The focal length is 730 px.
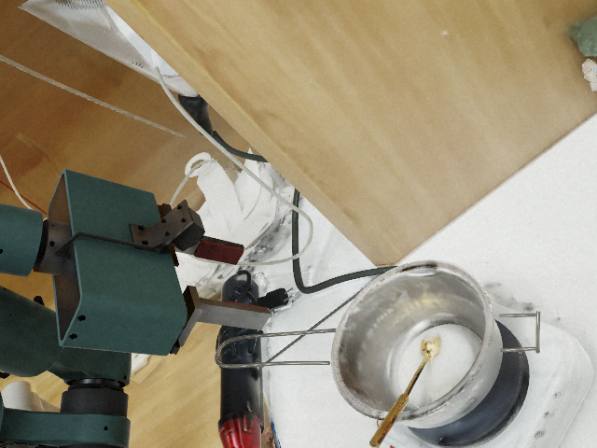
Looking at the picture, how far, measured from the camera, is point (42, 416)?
62.0 cm

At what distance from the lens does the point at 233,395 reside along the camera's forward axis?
0.698 meters

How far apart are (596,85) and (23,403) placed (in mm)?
641

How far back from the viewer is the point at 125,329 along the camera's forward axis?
1.559ft

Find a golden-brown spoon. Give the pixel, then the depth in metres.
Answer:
(434, 350), 0.544 metres

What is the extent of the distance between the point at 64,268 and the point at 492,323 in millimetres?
288

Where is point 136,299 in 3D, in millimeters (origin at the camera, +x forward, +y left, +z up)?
(474, 105, -49)

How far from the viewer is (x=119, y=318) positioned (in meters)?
0.467

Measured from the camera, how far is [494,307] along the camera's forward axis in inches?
22.27

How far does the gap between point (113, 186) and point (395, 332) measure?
0.248 metres

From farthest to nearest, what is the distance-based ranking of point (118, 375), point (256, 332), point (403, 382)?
1. point (256, 332)
2. point (118, 375)
3. point (403, 382)

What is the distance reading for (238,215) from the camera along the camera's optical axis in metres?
0.847

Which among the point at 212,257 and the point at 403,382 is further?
the point at 212,257

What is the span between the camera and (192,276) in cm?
84.0

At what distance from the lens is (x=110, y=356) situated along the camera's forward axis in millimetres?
660

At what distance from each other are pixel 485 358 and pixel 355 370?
0.111 meters

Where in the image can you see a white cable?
[304, 249]

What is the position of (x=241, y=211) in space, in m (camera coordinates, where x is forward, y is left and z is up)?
(0.863, 0.068, 0.015)

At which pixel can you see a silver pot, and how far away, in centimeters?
(428, 303), 56.1 centimeters

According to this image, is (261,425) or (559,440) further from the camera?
(261,425)
